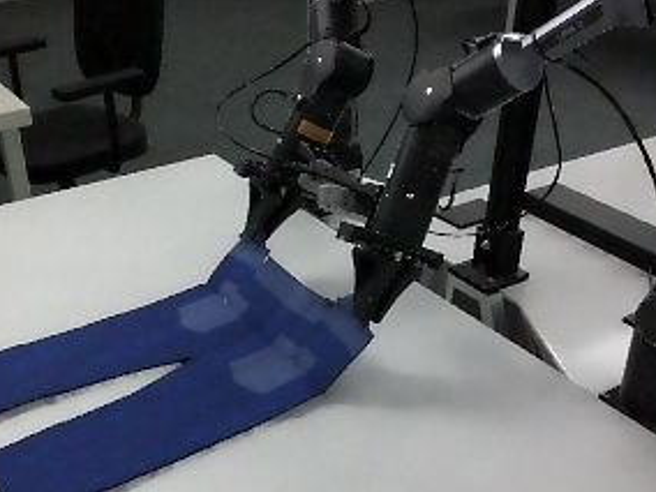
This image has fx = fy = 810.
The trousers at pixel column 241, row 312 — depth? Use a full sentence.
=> Measured from the camera, the trousers at pixel column 241, row 312 is 97.1 cm away.
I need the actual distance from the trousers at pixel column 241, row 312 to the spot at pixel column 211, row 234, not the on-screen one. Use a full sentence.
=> The distance of the trousers at pixel column 241, row 312 from the spot at pixel column 211, row 234 is about 24.9 cm.
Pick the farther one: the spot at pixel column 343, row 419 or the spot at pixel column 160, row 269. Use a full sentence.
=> As for the spot at pixel column 343, row 419 and the spot at pixel column 160, row 269, the farther away is the spot at pixel column 160, row 269.
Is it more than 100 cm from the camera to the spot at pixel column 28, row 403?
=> No
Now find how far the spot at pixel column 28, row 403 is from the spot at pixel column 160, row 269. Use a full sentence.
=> Taking depth into account, the spot at pixel column 160, row 269 and the spot at pixel column 28, row 403 are 32.1 cm apart.
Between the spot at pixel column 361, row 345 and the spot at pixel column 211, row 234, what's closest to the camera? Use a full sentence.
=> From the camera's viewpoint, the closer of the spot at pixel column 361, row 345 and the spot at pixel column 211, row 234 is the spot at pixel column 361, row 345.
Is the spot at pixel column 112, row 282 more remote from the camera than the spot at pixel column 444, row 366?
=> Yes
